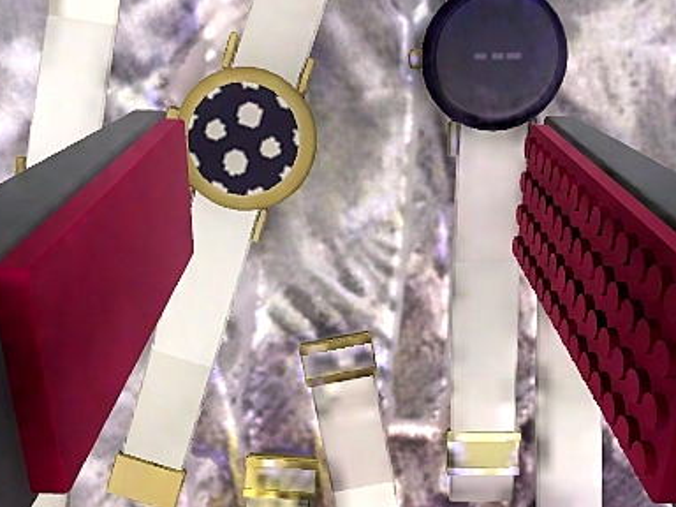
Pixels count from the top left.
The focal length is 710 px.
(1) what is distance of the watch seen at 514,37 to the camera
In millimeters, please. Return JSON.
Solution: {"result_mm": 171}
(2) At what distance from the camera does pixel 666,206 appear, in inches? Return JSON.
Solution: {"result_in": 2.6}
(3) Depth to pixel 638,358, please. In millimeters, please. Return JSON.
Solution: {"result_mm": 65}
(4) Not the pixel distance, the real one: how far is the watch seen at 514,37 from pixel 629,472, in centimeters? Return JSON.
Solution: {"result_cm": 12.1}
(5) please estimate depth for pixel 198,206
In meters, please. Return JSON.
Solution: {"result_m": 0.182}
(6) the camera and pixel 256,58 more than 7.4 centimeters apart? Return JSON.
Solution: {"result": true}
